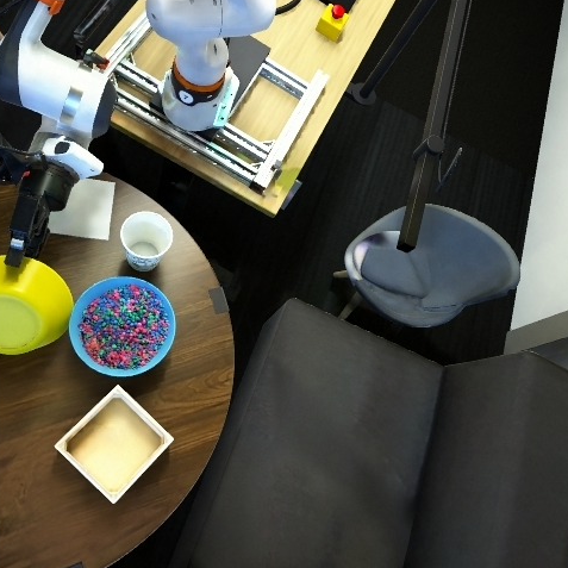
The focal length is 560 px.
The image puts the blue bowl located at (75,320) at a depth of 0.95 meters.
The chair located at (453,270) appears at a camera distance of 1.81 meters.
The distance from the camera to pixel (268,279) minus the distance to pixel (19,314) comes out to 1.41 meters.
